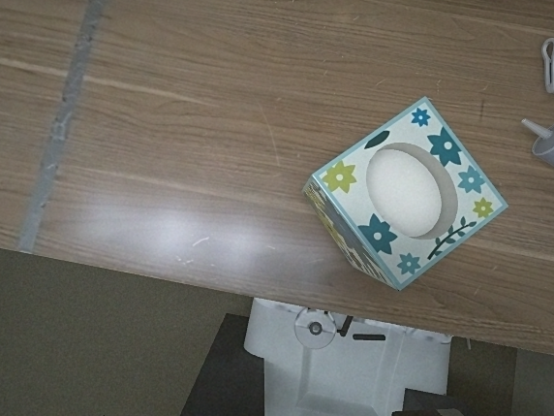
Looking at the spot at (527, 179) and the floral tissue box at (386, 182), the one further back is the spot at (527, 179).
The camera is separated from the spot at (430, 68) by 39.7 cm.
Out of the spot at (246, 58) and the spot at (538, 366), closest to the camera is the spot at (246, 58).
Of the spot at (354, 92) and the spot at (292, 404), the camera is farther from the spot at (292, 404).
The distance of the spot at (538, 366) from the floral tissue box at (386, 182) is about 130.8 cm.
As far as I can tell, the spot at (276, 193) is 37.6 cm from the camera.
